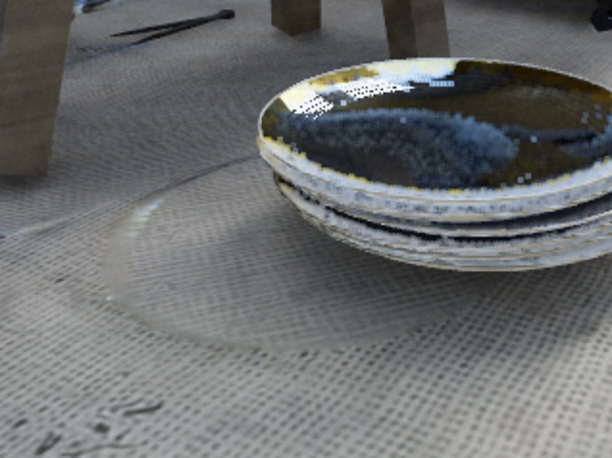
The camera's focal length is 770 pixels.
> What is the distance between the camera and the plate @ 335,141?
approximately 438mm
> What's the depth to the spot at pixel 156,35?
approximately 878mm
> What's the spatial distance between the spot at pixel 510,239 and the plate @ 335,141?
approximately 119mm
